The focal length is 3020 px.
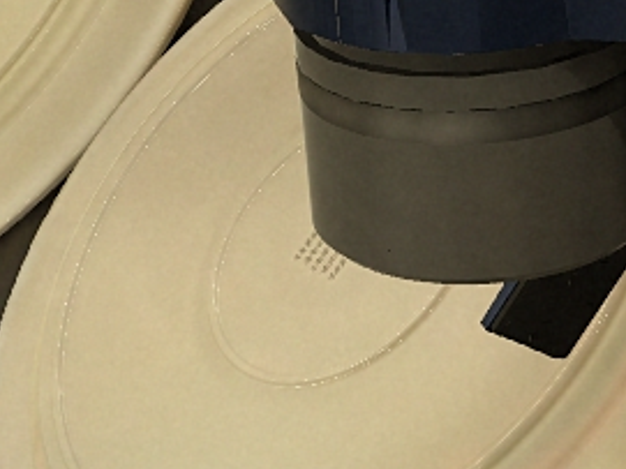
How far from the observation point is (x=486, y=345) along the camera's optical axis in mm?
853

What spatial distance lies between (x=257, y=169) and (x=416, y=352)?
0.363ft

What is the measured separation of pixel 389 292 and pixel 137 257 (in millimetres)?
109

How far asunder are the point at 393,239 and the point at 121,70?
544 mm

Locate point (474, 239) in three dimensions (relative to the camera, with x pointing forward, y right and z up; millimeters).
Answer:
(502, 27, -1)

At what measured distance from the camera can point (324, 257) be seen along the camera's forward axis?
912 mm

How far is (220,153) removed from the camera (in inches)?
38.07

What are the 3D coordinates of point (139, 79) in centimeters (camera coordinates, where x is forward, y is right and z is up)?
(103.8, -5.9, 5.3)

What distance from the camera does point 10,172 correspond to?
41.17 inches

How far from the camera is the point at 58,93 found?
105.0cm

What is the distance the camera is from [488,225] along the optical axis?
50.1 centimetres

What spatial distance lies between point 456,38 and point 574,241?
1.75 inches

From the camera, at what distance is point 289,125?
3.131 feet

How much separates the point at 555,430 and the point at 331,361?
8.9 centimetres

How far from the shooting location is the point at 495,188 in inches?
19.61

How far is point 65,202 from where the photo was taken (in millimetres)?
1021

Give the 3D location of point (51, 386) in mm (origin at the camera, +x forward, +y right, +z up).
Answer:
(953, -82, -48)
